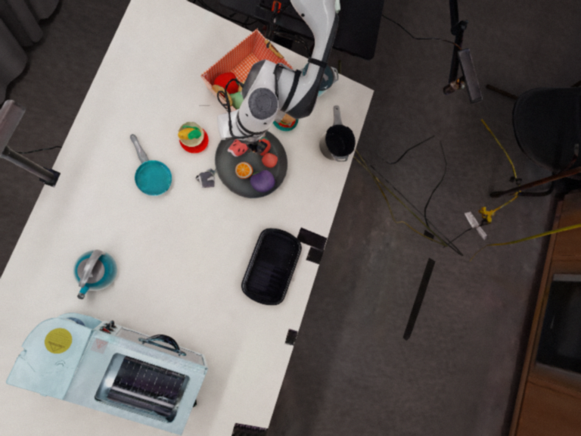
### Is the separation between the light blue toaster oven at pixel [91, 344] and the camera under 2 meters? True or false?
true

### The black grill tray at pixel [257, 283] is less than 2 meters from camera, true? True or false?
true

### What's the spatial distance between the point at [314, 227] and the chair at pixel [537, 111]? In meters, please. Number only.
1.57

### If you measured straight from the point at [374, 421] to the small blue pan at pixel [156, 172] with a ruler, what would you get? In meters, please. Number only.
1.78

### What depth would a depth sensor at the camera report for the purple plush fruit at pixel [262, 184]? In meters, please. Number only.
1.36

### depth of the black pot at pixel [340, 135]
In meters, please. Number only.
1.52

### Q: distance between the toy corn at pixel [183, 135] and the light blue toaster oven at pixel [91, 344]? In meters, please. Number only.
0.66

